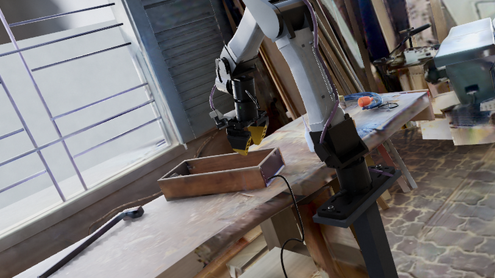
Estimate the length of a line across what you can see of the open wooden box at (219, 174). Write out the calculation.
Physical size: about 37.2 cm
Opposite edges: (158, 183), (285, 165)
Apparent size = sqrt((285 - 158)^2 + (183 - 165)^2) = 128 px
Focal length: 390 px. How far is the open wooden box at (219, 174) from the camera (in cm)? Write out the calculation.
Depth = focal length * physical size / apparent size = 390 * 37.2 / 128 = 113.3 cm
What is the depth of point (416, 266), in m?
1.595
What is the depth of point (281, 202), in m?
0.948
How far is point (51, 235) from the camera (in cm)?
153.9
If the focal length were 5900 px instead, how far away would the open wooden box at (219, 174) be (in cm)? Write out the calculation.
Depth = focal length * physical size / apparent size = 5900 * 37.2 / 128 = 1714.7 cm
